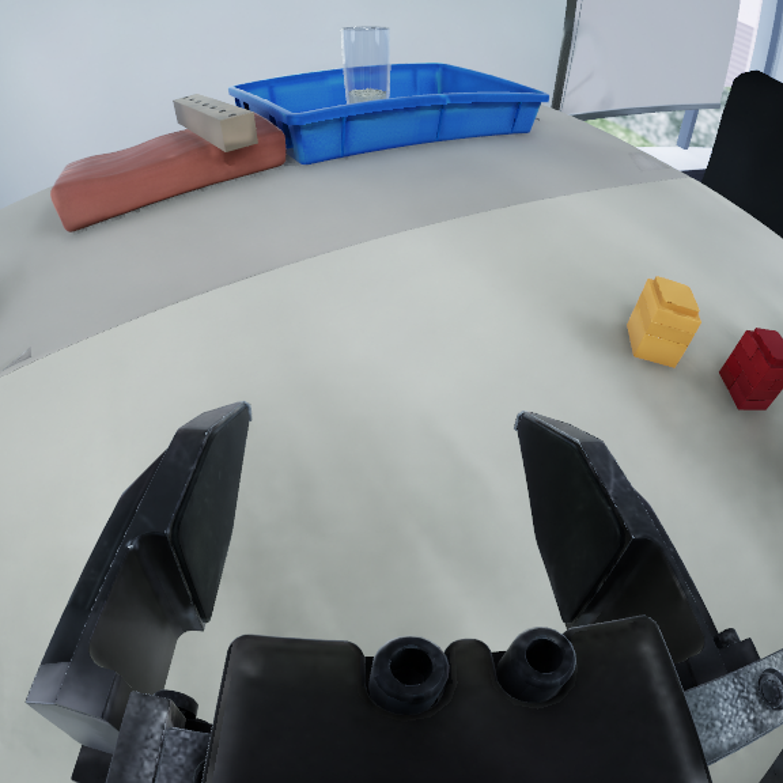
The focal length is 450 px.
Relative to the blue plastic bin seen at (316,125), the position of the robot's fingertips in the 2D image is lower.
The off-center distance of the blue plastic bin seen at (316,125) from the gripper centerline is 0.048 metres to the left.
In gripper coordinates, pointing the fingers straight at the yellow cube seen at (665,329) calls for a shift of 0.171 metres to the right and 0.019 metres down.
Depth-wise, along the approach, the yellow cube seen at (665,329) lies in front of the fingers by 0.117 metres.
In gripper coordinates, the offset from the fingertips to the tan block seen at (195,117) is 0.174 metres to the left, 0.097 metres up and 0.385 metres forward.
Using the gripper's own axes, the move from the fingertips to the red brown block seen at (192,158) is 0.164 metres to the left, 0.054 metres up and 0.341 metres forward.
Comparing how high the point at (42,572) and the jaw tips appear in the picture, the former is lower.
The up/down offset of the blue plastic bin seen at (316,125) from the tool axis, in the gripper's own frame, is 0.079 metres up.
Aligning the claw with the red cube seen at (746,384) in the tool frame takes 0.231 metres to the right and 0.036 metres down.
